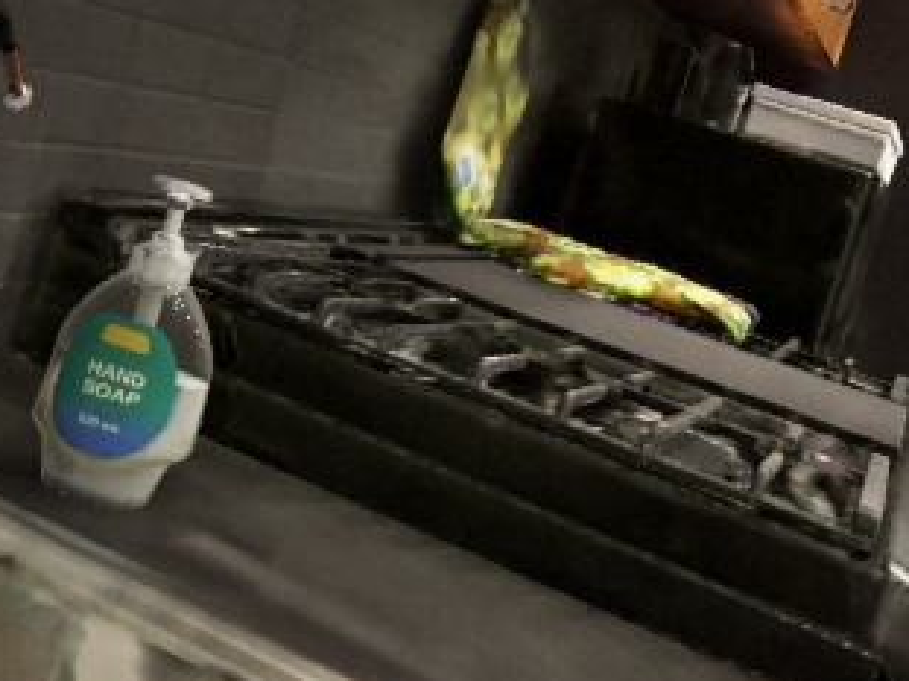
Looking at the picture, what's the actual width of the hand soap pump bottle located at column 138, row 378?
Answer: 8.2cm.
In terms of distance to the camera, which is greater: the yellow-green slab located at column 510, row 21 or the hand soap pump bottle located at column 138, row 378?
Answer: The yellow-green slab.
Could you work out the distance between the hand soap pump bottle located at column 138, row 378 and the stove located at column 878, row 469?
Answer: 47.9cm.
